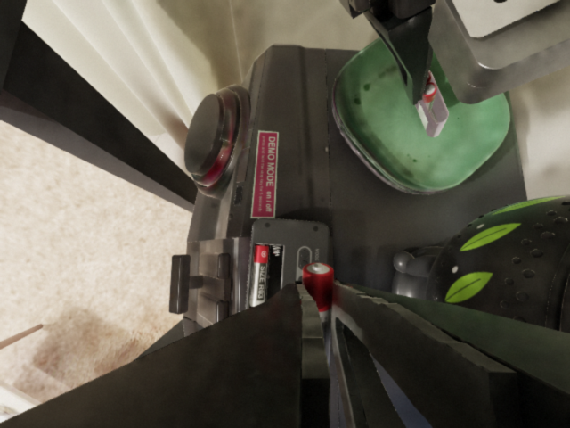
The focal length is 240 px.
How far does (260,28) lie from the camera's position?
23.3 centimetres

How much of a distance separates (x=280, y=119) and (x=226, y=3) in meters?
0.127

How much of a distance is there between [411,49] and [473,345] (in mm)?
156

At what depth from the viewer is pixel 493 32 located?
0.251 feet

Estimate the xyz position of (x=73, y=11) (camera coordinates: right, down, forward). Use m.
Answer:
(-0.451, -0.432, 0.503)

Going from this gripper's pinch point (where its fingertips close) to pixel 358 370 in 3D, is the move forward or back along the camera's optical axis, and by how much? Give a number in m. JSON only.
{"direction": "back", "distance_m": 0.022}

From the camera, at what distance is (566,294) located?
75mm

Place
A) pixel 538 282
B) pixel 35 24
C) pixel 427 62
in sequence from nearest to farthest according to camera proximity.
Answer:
pixel 538 282, pixel 427 62, pixel 35 24

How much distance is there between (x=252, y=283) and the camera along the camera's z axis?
170mm

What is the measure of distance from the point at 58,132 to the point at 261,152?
0.204m

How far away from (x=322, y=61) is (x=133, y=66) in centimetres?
68.4

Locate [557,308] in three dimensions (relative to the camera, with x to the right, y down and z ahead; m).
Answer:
(0.088, 0.030, 0.076)

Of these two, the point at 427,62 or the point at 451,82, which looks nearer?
the point at 451,82

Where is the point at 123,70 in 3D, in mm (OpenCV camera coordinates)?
(-464, -410, 677)

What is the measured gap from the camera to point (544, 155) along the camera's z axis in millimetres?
246

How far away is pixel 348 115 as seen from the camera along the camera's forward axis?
0.677 ft

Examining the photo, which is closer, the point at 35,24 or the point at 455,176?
the point at 455,176

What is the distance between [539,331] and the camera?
0.094 ft

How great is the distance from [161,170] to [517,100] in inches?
20.13

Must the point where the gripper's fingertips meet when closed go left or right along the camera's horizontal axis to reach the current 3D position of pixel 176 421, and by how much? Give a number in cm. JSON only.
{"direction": "left", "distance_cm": 1.8}

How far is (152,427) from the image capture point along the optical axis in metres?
0.014

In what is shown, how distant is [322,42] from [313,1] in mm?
55

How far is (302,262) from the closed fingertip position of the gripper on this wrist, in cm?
8.6

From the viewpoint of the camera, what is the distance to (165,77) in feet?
1.827

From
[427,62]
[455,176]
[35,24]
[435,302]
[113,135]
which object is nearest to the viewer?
[435,302]

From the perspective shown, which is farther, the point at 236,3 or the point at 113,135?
the point at 113,135

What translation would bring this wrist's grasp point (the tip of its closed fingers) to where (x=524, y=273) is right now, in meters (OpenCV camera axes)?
(0.077, -0.008, 0.002)
